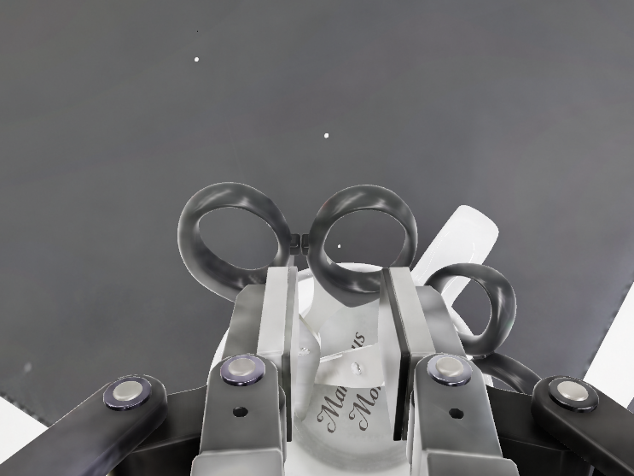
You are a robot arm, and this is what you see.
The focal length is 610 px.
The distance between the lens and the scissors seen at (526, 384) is 15.0 centimetres.
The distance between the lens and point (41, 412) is 29.7 centimetres.
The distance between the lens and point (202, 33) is 31.3 centimetres.
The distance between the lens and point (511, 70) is 29.1 centimetres.
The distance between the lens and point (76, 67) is 31.9 centimetres.
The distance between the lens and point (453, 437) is 9.0 centimetres.
